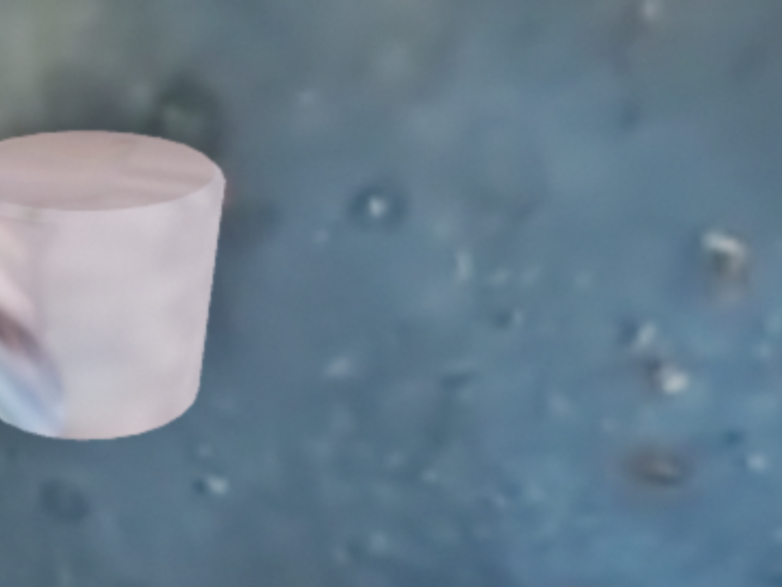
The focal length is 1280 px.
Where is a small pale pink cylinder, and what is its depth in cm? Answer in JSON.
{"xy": [44, 225], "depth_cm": 25.4}
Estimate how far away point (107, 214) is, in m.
0.255
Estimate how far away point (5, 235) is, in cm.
25.8
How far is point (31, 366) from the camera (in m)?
0.273
